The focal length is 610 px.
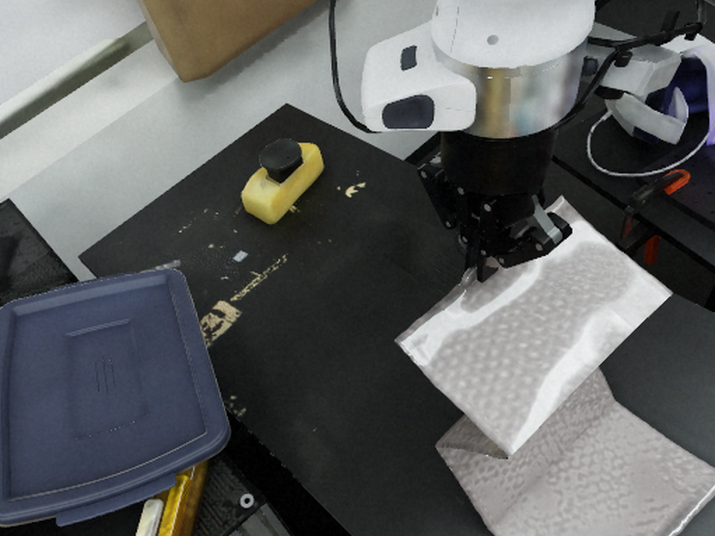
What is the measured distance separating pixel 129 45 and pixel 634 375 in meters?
1.270

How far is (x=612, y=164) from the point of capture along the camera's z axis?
96.5 centimetres

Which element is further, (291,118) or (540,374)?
(291,118)

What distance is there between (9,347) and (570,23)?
2.325 ft

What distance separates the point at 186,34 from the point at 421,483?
100.7 centimetres

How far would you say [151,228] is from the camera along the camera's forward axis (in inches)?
40.83

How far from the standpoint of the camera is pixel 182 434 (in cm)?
62.3

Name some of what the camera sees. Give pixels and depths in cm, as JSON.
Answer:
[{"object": "blue plastic bin lid", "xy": [119, 416], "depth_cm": 65.8}]

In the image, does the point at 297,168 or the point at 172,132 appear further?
the point at 172,132

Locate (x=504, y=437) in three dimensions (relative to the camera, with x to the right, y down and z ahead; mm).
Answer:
(114, 135, 482)

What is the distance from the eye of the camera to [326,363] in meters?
0.810

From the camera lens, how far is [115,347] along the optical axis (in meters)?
0.748

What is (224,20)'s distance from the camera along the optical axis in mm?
1301

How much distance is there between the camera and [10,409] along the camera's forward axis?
0.652m

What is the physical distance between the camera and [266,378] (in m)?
0.806

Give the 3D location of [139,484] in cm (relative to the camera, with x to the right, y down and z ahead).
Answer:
(-22.1, 21.9, 57.3)

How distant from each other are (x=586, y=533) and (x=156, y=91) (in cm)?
115.9

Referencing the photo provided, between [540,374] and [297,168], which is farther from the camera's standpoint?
[297,168]
